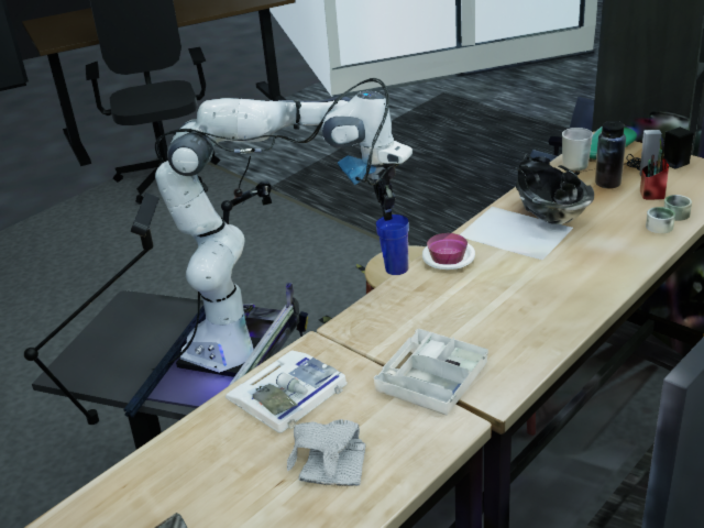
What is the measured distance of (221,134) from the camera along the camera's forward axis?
7.459 ft

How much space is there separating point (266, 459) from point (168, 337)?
36.29 inches

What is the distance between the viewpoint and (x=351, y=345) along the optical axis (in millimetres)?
2332

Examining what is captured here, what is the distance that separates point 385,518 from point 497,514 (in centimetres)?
51.9

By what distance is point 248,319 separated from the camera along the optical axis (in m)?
2.852

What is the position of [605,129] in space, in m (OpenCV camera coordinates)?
(0.810, -0.431, 2.846)

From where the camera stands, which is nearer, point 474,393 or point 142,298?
point 474,393

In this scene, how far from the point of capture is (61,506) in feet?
6.338

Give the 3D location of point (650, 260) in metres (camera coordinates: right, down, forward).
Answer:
(0.860, -0.011, 2.566)

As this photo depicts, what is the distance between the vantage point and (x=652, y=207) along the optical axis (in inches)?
110.88

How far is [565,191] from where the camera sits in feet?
8.727

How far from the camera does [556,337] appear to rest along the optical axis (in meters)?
2.299

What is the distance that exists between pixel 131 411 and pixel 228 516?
2.299 feet

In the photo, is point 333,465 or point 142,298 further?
point 142,298

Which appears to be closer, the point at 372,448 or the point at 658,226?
the point at 372,448

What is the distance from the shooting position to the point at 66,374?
105.56 inches

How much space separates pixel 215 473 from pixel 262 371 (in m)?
0.348

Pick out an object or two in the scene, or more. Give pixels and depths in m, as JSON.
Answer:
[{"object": "light grey box", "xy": [459, 382], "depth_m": 2.172}, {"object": "black bike helmet", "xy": [565, 191], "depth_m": 2.660}, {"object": "grey packet", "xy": [320, 375], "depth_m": 2.188}, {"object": "blue cup", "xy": [397, 232], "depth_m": 2.360}, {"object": "grey cloth", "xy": [327, 444], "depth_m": 1.937}, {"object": "white paper sheet", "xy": [484, 229], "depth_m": 2.774}]
